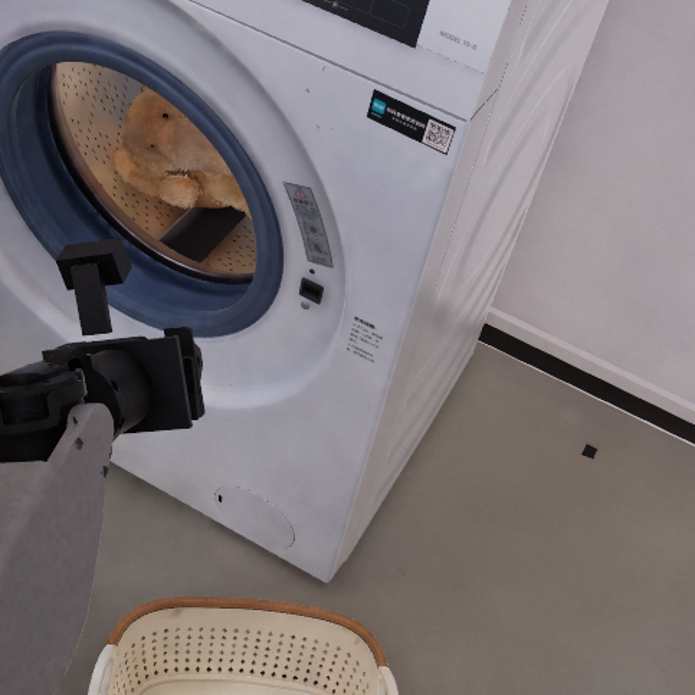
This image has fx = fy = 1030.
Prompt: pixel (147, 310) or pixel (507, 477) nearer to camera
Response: pixel (147, 310)

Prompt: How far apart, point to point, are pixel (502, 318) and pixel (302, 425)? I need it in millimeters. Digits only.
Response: 563

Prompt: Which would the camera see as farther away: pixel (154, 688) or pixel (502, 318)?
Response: pixel (502, 318)

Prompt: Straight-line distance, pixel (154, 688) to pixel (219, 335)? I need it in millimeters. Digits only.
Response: 417

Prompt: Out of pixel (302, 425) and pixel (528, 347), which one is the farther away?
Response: pixel (528, 347)

